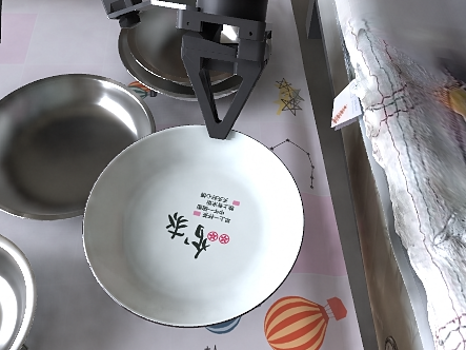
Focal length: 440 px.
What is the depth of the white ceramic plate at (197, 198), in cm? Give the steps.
Real size ≈ 17.8 cm
Edges: (82, 226), (304, 226)
Size in pixels = 304 - 82 = 222 px
Depth = focal length × real size / size in pixels = 440 × 17.8 / 222 = 35.3 cm
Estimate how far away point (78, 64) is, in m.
0.554
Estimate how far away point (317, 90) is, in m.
1.180
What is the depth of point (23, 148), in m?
0.488
